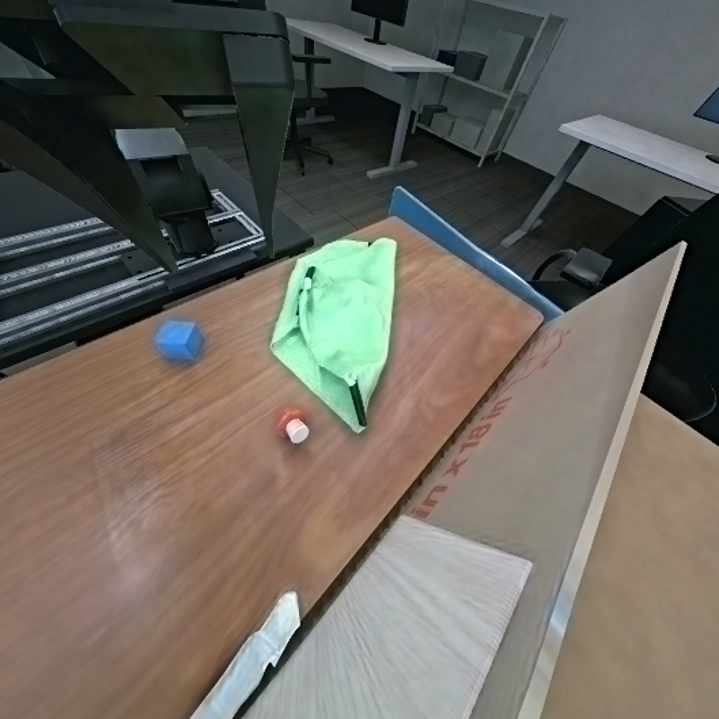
Work out how far the green cloth at pixel (355, 330) is from the camera's viewpoint.
[A] 18 cm
[B] 53 cm
[C] 11 cm
[D] 31 cm

[D]

Depth estimate for the spot at pixel (118, 169), please.
[A] 13 cm
[B] 6 cm
[C] 59 cm
[D] 28 cm

[A]

how far away is the spot at pixel (328, 718) from the camera in this shot
[A] 9 cm
[B] 13 cm

[B]

Which is closer: the spot at pixel (48, 687), the spot at pixel (201, 156)?
[A] the spot at pixel (201, 156)
[B] the spot at pixel (48, 687)

[B]

Where along the depth axis is the blue block at pixel (185, 336), counting from the camera?
[A] 26 cm
[B] 48 cm

[A]

How far into the scene is the spot at pixel (64, 25), counting from the camera?
[A] 1 cm
[B] 2 cm
[C] 6 cm
[D] 3 cm

[C]

From where this photo was taken, how far away is the spot at pixel (366, 458)?
[A] 14 cm
[B] 48 cm
[C] 88 cm
[D] 26 cm

[D]

